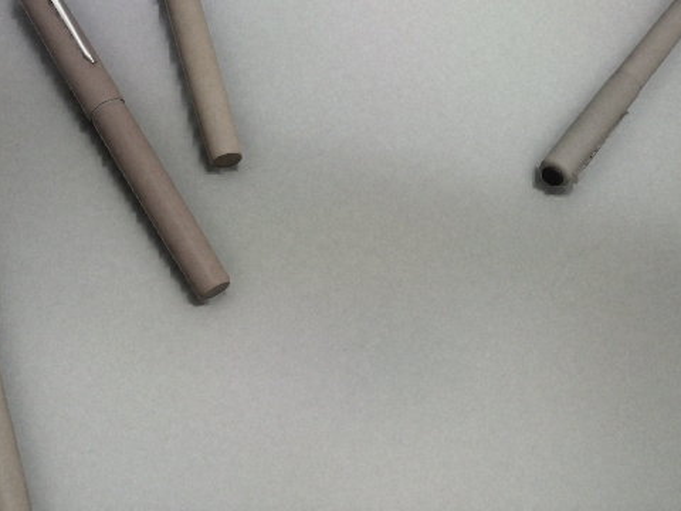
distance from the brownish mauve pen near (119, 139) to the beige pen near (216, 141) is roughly 33 millimeters
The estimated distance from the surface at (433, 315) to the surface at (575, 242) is 69 millimeters.
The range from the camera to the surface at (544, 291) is 316 millimeters.
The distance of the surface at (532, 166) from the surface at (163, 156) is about 145 millimeters.
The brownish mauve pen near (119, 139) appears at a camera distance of 286 millimeters.
